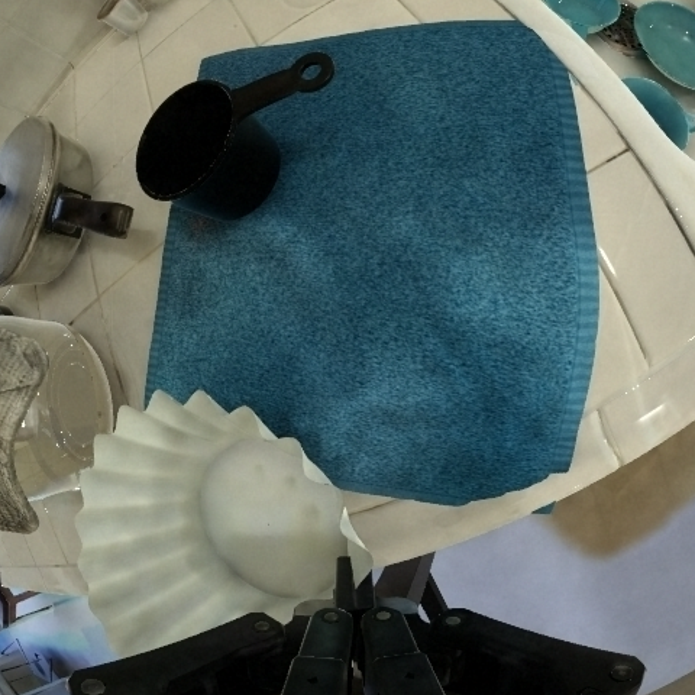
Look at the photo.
Measured from the camera, the black measuring cup located at <209, 157> is 0.25 m away.
The image puts the surface at <396, 649> at a depth of 0.08 m.
The distance between the lens and the oval teal dish located at <675, 25> is 0.26 m.
Looking through the camera, the surface at <54, 281> is about 0.33 m away.
Between the surface at <297, 616> and the surface at <187, 91>, the lens is nearest to the surface at <297, 616>.
The direct distance between the black measuring cup located at <209, 157> and the oval teal dish located at <675, 25> works out to 0.58 m.
Measured from the camera, the surface at <407, 110> is 0.21 m away.
